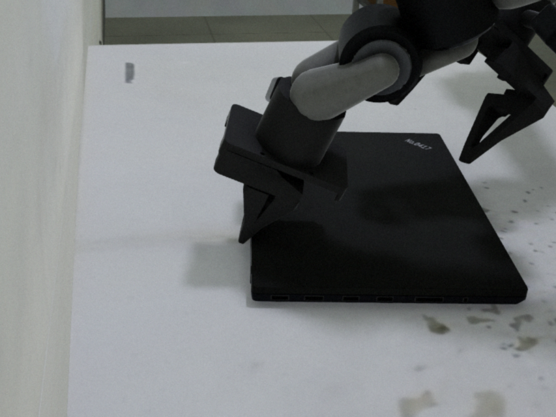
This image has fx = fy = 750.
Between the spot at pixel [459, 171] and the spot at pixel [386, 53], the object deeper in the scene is the spot at pixel [459, 171].
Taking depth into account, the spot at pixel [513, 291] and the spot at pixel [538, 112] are 17.0 centimetres apart.
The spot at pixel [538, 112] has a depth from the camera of 65.0 centimetres.
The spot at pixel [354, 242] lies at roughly 62.9 centimetres from the camera.
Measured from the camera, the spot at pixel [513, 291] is 57.5 centimetres away.
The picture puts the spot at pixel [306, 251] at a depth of 61.3 centimetres.
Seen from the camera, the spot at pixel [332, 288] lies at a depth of 56.9 centimetres.
